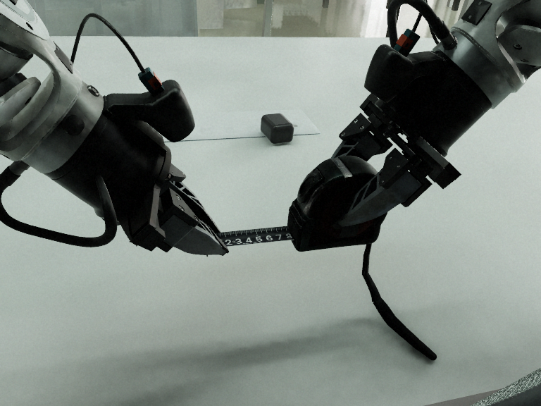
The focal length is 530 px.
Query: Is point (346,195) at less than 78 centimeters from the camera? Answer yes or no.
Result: Yes
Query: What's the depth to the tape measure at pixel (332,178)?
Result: 48 centimeters
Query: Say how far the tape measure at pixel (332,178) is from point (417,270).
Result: 26 centimeters
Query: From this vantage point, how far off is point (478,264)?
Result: 69 centimeters
